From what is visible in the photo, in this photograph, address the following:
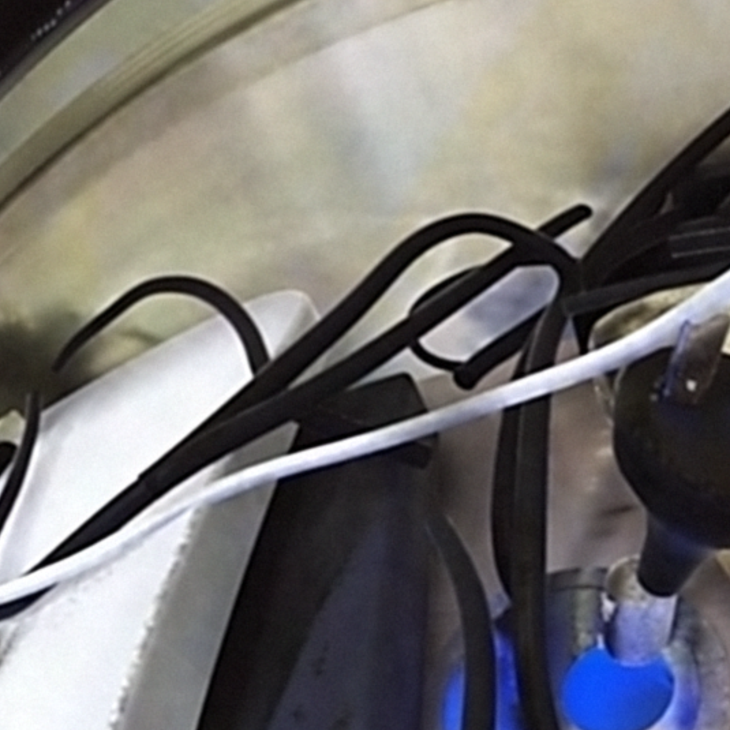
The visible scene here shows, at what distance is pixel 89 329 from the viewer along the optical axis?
21.2 cm

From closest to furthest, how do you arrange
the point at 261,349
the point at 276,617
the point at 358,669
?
the point at 358,669, the point at 276,617, the point at 261,349

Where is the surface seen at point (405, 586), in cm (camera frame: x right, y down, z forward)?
(0.8, 4.7, 12.3)

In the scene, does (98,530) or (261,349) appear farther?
(261,349)

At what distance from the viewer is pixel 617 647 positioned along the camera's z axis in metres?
0.100

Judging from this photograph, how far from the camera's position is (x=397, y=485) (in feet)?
0.454

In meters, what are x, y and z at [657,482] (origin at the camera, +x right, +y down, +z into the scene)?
(0.036, 0.013, 0.068)

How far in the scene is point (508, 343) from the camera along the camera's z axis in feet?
0.539

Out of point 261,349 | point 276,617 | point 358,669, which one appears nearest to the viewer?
point 358,669

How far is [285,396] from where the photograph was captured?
0.393 ft

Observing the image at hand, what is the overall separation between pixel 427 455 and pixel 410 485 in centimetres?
2.1

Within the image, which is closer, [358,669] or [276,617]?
[358,669]

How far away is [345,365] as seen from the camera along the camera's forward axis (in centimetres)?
12.8

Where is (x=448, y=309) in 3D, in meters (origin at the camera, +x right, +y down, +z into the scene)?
(0.019, -0.014, 0.145)

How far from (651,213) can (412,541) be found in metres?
0.127

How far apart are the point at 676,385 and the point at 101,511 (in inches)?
3.93

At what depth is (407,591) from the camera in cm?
12.3

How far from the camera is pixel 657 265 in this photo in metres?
0.168

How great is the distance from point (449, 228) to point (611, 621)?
0.370 ft

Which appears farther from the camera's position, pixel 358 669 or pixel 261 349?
pixel 261 349

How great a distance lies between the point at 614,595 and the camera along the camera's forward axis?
3.84 inches
